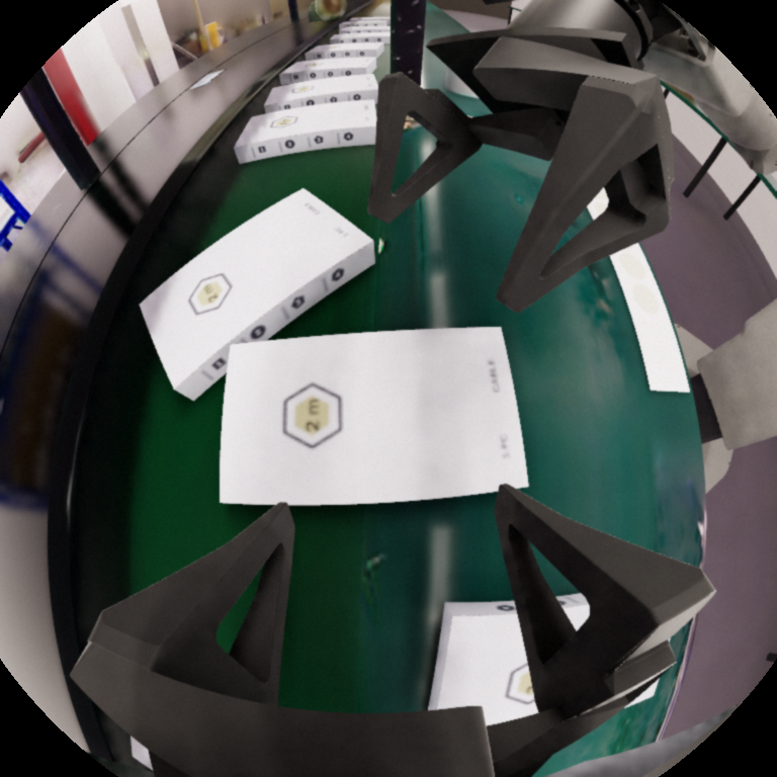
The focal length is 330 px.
To be level with pixel x=271, y=286, the gripper must still advance 15.9 centimeters.
I need to move sideways to line up with the white box located at x=360, y=410, and the move is 1.6 centimeters to the left.
From the fingertips, the distance to pixel x=312, y=358 comes to 12.7 centimeters.
Along the gripper's pointing direction, the white box located at x=360, y=410 lies ahead of the fingertips by 9.2 centimeters.
In the plane normal to the approach direction, the tool must move to align with pixel x=271, y=286 by 8.6 centimeters to the left and 6.2 centimeters up.
